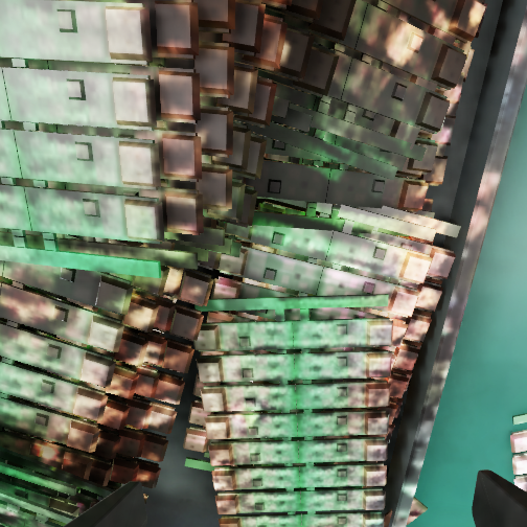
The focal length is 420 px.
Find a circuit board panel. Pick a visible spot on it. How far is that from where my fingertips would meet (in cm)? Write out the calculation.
Where the fingertips would meet: pixel (309, 496), depth ≈ 10.9 cm
Circuit board panel: pixel (244, 367), depth ≈ 14.4 cm
Forward = object depth − fingertip depth = 14.4 − 10.9 = 3.5 cm
Right of the fingertips ≈ -2.3 cm
Down from the fingertips ≈ -2.7 cm
Straight-line distance = √(forward² + right² + down²) = √(3.5² + (-2.3)² + (-2.7)²) = 5.0 cm
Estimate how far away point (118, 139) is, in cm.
8.9
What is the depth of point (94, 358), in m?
0.118
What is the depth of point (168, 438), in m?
0.174
